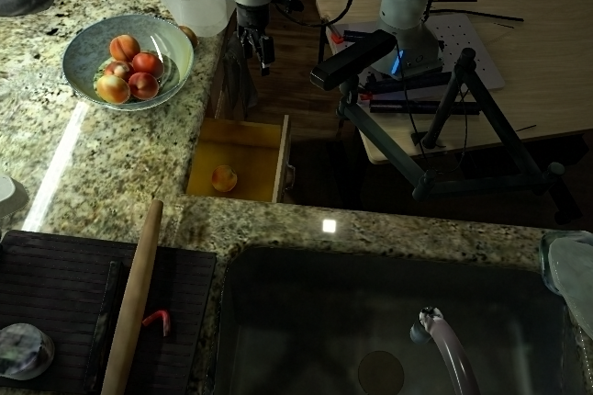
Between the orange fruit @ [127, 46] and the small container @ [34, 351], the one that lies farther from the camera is the orange fruit.
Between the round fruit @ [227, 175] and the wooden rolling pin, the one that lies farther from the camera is the round fruit.
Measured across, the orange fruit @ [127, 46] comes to 6.9 cm.
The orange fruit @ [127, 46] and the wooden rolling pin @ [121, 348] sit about 70.6 cm from each other.
